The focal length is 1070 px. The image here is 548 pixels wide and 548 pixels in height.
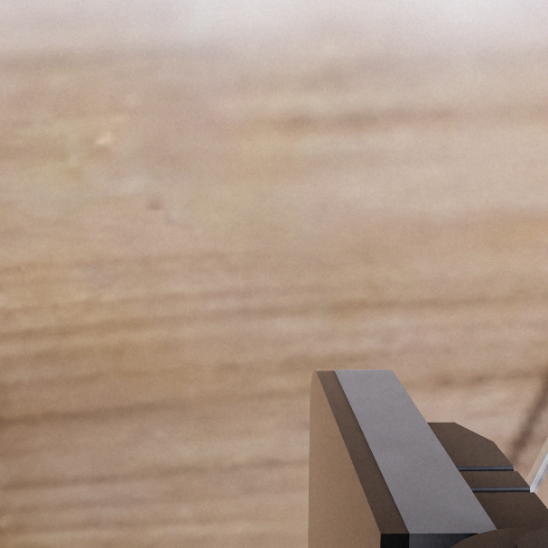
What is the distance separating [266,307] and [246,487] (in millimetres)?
38

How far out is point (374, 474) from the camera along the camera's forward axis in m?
0.069

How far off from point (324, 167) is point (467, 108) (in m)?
0.030

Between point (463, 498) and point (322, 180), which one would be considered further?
point (322, 180)

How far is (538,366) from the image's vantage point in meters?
0.222

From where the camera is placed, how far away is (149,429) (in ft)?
0.712

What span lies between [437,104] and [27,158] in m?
0.081

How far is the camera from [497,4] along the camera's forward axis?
0.209 meters

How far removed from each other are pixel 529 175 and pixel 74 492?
0.366 ft

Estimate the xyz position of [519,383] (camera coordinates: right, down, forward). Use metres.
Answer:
(0.050, 0.022, 0.222)

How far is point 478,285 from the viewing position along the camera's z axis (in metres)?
0.218

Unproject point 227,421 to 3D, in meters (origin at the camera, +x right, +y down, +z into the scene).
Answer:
(-0.009, 0.030, 0.218)

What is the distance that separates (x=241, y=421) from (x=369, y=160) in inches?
2.31

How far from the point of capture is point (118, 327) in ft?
0.699

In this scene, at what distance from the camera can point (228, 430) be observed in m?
0.218

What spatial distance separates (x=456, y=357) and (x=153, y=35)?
0.088 m

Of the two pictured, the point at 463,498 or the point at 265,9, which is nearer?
the point at 463,498

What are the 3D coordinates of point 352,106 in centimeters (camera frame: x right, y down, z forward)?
(1.5, -3.3, 21.0)

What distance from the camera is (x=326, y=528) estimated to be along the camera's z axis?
0.281 ft

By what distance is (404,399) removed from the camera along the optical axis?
0.085 meters
